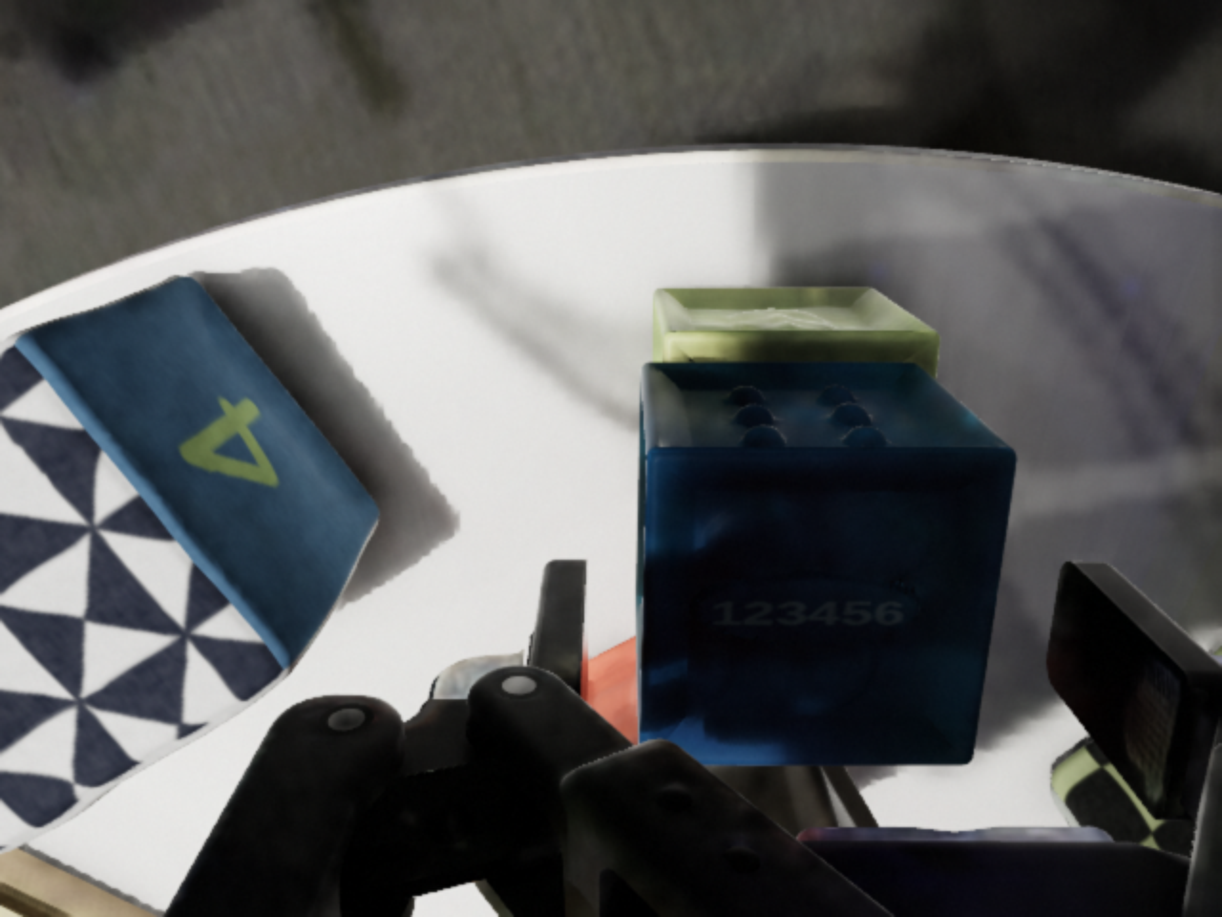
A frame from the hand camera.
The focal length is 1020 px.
### How far away does the blue cube @ 753,583 sit from the point where this was shot?
Options: 28.3 centimeters | 51.8 centimeters | 15.5 centimeters | 94.6 centimeters
15.5 centimeters

### how wide is the blue cube @ 753,583, more than 11 centimeters?
Options: No | Yes
No

